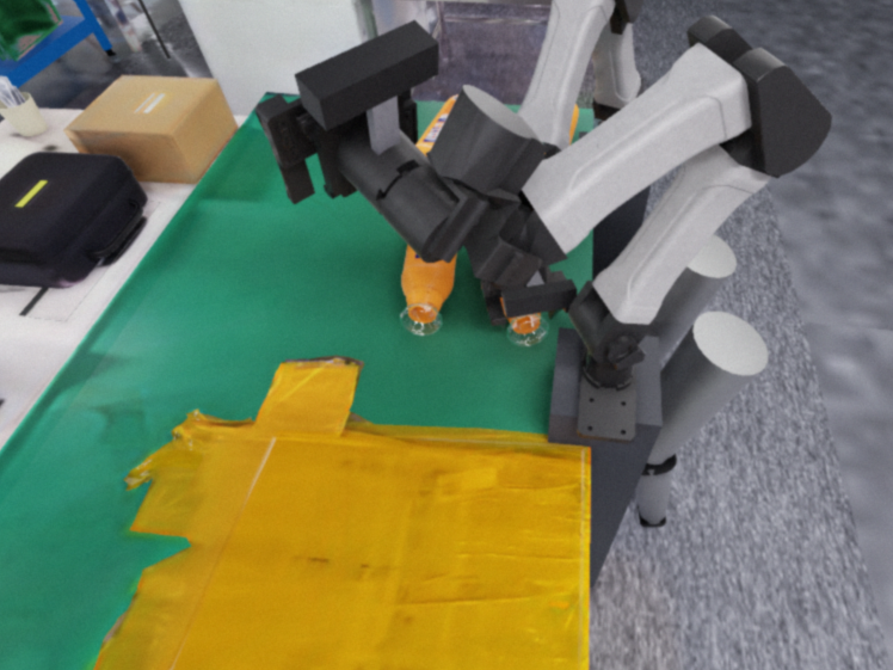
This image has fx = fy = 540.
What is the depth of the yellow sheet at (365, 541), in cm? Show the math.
True size ~ 56.6 cm
Edge pixels: (136, 515), (589, 568)
Size in the image = sqrt((589 - 136)**2 + (568 - 515)**2) = 456 px
Distance = focal length * true size / size in the image = 540 * 56.6 / 456 = 67.0 cm
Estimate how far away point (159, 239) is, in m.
0.99
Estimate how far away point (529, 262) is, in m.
0.44
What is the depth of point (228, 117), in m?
1.20
